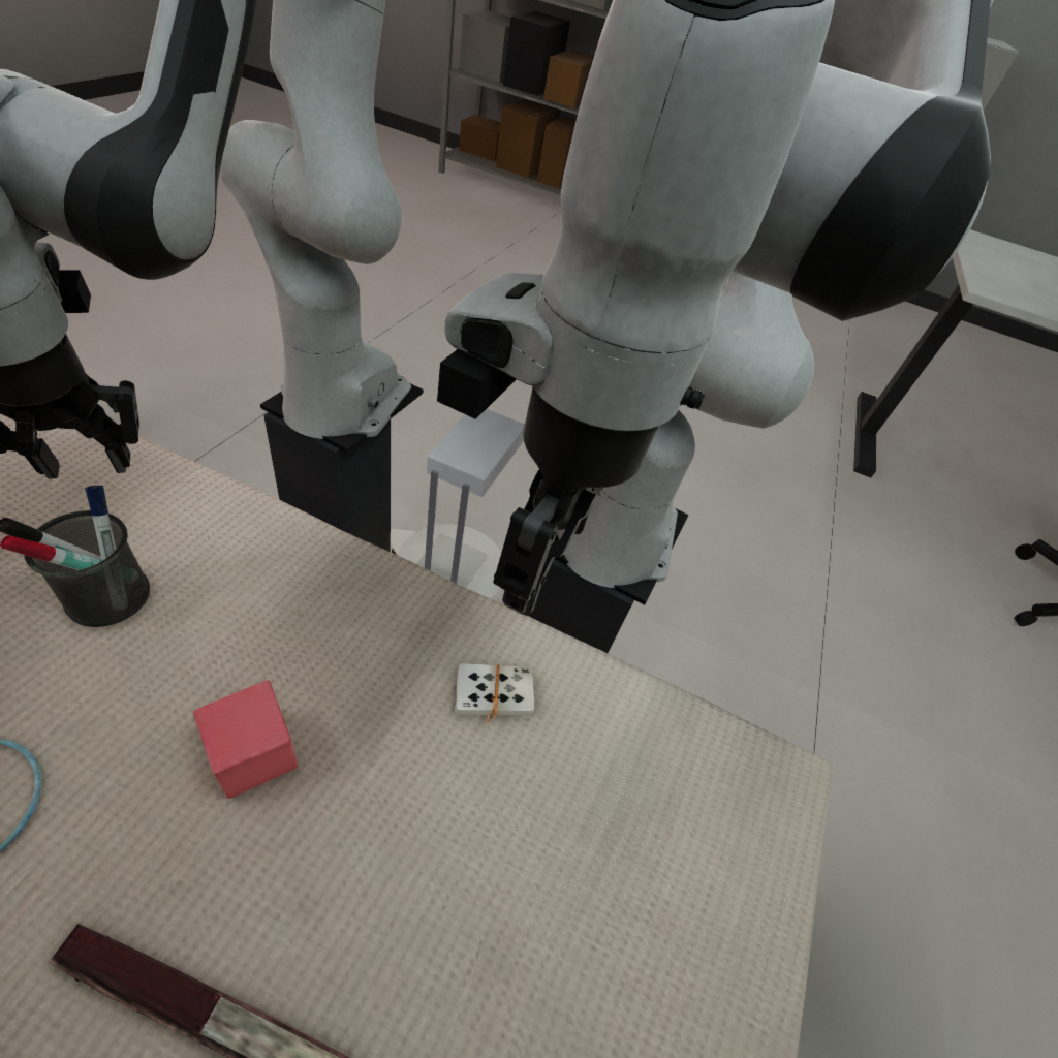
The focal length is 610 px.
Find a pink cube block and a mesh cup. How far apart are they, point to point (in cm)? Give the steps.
Pink cube block: pixel (245, 753), depth ≈ 54.6 cm
Mesh cup: pixel (103, 596), depth ≈ 64.6 cm
Offset across the image ≈ 23.7 cm
Depth offset = 64.6 − 54.6 = 10.0 cm
Distance = √(offset across the image² + depth offset²) = √(23.7² + 10.0²) = 25.7 cm
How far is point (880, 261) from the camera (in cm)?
27.5
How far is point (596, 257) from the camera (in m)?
0.255
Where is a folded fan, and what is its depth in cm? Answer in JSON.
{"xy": [92, 964], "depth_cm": 47.6}
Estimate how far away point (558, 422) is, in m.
0.320
